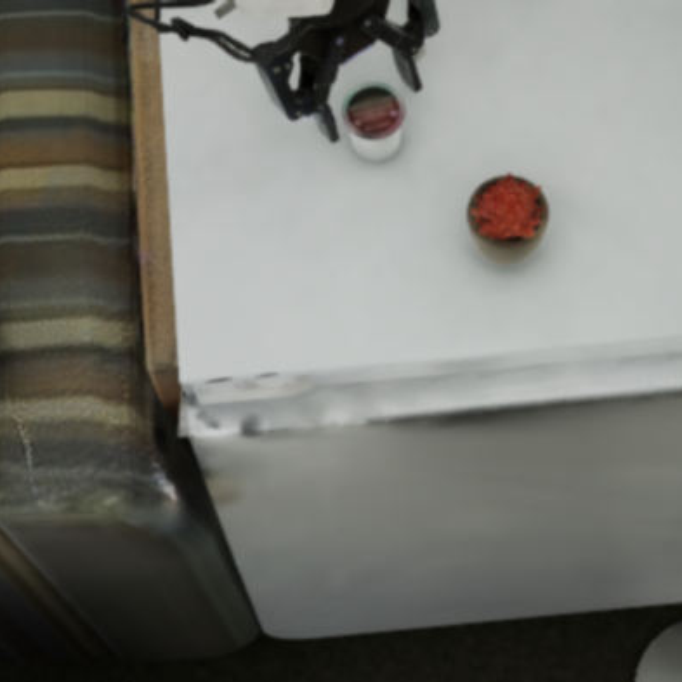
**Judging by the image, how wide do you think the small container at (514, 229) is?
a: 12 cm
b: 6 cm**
b

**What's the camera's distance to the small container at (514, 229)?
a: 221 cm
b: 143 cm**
b

